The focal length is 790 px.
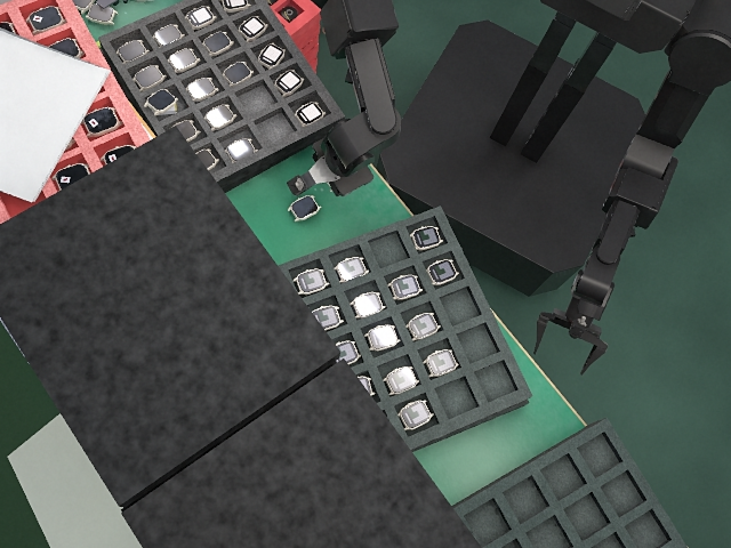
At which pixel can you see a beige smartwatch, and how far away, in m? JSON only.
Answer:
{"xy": [271, 50], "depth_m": 1.495}

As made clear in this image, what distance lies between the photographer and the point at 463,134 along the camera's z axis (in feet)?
6.992

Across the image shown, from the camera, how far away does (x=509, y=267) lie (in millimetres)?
2128

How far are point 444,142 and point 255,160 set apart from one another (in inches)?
32.71

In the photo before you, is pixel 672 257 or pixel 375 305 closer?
pixel 375 305

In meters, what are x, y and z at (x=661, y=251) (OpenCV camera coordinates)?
(0.887, -0.067, 2.362)

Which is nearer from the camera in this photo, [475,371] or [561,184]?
[475,371]

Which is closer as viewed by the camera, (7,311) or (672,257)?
(7,311)

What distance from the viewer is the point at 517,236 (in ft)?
6.728

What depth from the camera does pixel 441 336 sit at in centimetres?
134.4

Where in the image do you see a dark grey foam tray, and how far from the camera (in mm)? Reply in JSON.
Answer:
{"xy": [267, 131], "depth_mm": 1454}

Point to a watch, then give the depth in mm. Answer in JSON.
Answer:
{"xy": [306, 118], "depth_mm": 1457}

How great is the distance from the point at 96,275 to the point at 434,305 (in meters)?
0.593

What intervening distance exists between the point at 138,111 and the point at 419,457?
31.74 inches

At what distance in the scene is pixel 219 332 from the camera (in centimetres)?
97.6

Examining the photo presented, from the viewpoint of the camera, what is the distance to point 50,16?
1.224 meters

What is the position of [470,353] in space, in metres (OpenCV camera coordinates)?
(0.180, 0.136, 1.356)

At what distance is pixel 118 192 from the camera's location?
1.022 m

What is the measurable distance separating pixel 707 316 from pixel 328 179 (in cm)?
148.2

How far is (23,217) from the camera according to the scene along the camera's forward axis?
99.9cm
